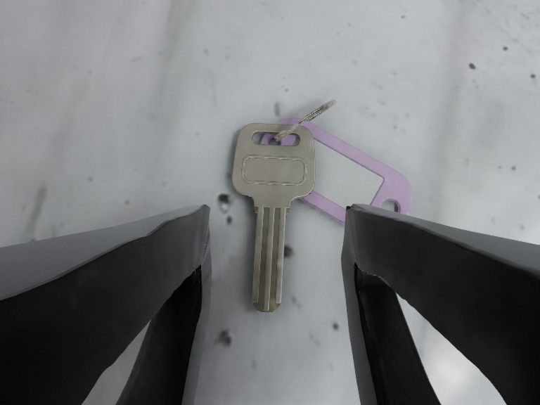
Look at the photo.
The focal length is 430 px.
Looking at this photo, what's the depth of the surface at [375, 211]?
a: 6.3 inches b: 2.8 inches c: 1.9 inches d: 4.2 inches
b: 2.8 inches
Tell me the distance between the surface at [292, 179] and the surface at [517, 48].
a: 0.4 inches b: 3.3 inches c: 0.8 inches d: 1.6 inches
b: 3.3 inches
Could you check if the lilac key tag @ [271, 172] is closer to the camera than 7 inches?
a: No b: Yes
b: Yes
Along the viewing direction, how far away is the surface at [192, 339]?
a: 5.0 inches b: 1.5 inches c: 2.8 inches
c: 2.8 inches
Judging from the image, how far is the lilac key tag @ [271, 172] from the surface at [115, 366]?
a: 11.0 inches b: 4.4 inches c: 2.8 inches d: 6.9 inches
c: 2.8 inches
